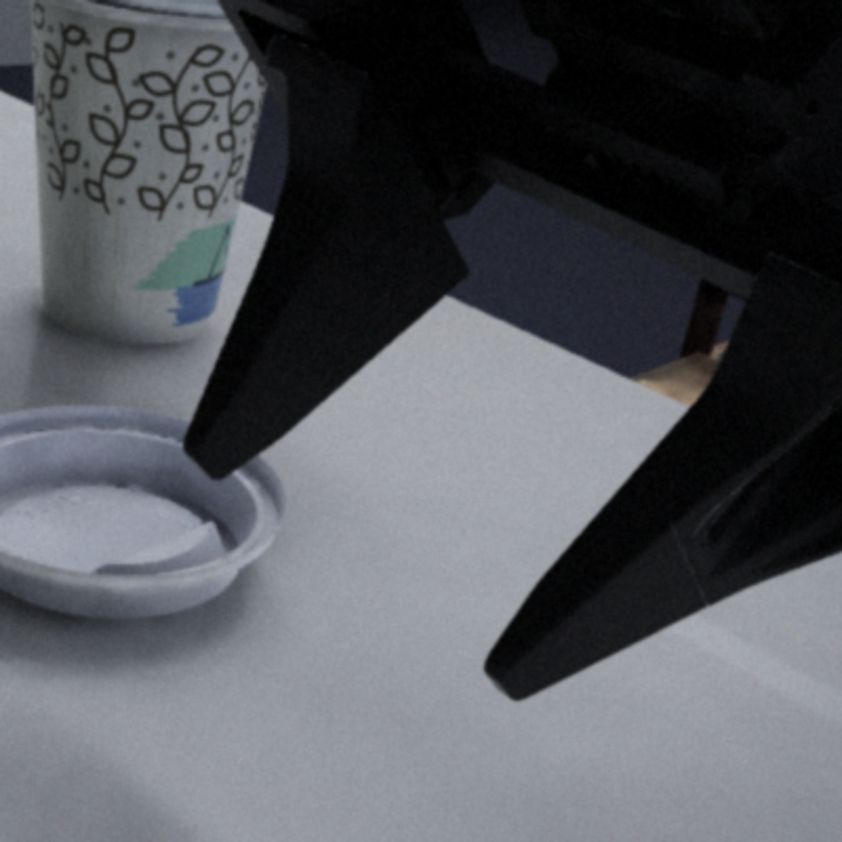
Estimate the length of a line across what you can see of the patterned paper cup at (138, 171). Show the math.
Real span ≈ 6.9 cm
Edge pixels: (37, 171), (246, 171)
Span in the image = 246 - 37 = 209 px
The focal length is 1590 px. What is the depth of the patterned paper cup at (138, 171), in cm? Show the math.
Distance from the camera = focal length × real span / span in the image = 1590 × 6.9 / 209 = 52.5 cm
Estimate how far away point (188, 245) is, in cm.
52.9
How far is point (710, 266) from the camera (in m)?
0.266
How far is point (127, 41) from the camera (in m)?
0.488
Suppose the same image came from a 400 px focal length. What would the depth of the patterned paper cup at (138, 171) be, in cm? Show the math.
Distance from the camera = focal length × real span / span in the image = 400 × 6.9 / 209 = 13.2 cm
